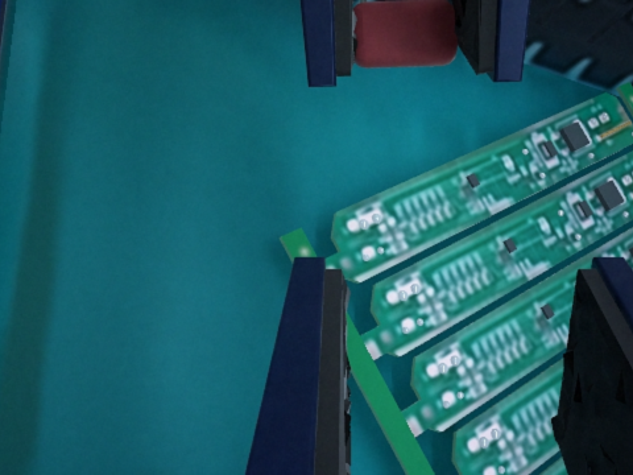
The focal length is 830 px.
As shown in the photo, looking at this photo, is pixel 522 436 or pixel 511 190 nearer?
pixel 522 436

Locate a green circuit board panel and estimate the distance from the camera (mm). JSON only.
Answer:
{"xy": [583, 217], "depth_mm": 198}

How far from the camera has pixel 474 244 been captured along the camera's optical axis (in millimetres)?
183

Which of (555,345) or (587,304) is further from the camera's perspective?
(555,345)

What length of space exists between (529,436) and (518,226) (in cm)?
4.8

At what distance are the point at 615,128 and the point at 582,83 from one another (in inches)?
0.72

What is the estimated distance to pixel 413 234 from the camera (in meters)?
0.177

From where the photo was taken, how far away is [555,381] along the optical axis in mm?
179

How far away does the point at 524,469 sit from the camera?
169 millimetres

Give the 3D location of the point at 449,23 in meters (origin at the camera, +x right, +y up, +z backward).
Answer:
(0.020, 0.033, -0.125)

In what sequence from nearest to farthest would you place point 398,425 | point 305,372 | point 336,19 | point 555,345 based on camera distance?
point 305,372 → point 336,19 → point 398,425 → point 555,345

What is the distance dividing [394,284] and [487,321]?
0.075ft

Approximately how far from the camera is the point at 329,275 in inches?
3.78

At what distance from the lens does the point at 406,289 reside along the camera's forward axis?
0.172 meters

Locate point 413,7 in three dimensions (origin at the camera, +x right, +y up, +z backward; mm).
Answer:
(15, 35, -125)

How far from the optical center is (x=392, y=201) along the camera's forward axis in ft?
0.584

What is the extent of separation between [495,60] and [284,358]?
5.2 cm

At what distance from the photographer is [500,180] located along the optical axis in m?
0.192
